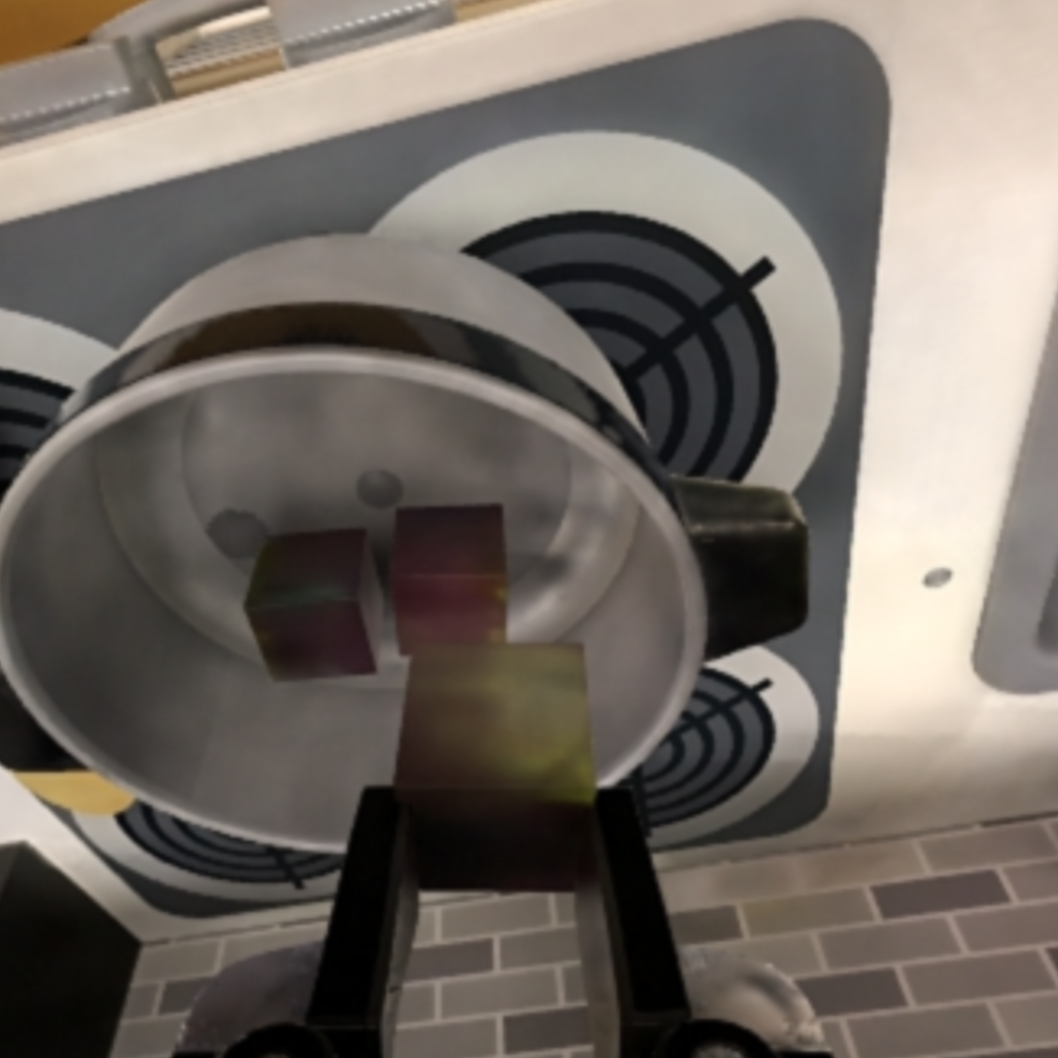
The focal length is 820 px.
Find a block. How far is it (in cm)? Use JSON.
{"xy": [507, 783], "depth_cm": 10.2}
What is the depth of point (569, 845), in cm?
10.9
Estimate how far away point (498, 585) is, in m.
0.178
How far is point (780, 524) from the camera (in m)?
0.132
